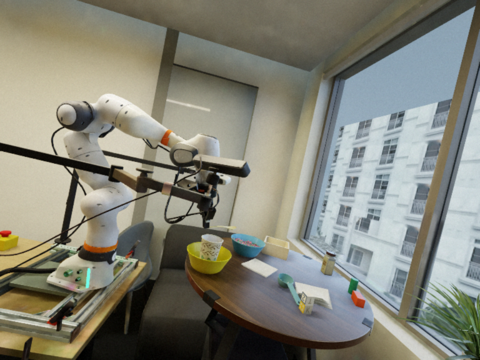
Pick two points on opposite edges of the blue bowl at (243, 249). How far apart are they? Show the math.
Real size ~ 14.7 cm
Edges: (231, 242), (261, 249)
Apparent size = sqrt((261 - 231)**2 + (249 - 242)**2) = 31 px
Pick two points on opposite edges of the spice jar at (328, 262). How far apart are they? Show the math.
Real size ~ 9.6 cm
Edges: (325, 274), (330, 255)
Apparent size = sqrt((330 - 325)**2 + (274 - 255)**2) = 20 px
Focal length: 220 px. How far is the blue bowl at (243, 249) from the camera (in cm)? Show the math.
Distance = focal length * real size / apparent size = 220 * 14.7 / 31 = 104.3 cm
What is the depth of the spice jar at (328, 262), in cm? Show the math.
Distance = focal length * real size / apparent size = 220 * 9.6 / 20 = 105.6 cm
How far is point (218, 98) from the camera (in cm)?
246.1
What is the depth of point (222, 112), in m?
2.48
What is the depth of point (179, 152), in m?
0.77
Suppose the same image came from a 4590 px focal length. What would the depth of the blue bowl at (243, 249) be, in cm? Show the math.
Distance = focal length * real size / apparent size = 4590 * 14.7 / 31 = 2176.5 cm
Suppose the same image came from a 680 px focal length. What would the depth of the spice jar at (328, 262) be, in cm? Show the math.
Distance = focal length * real size / apparent size = 680 * 9.6 / 20 = 326.4 cm
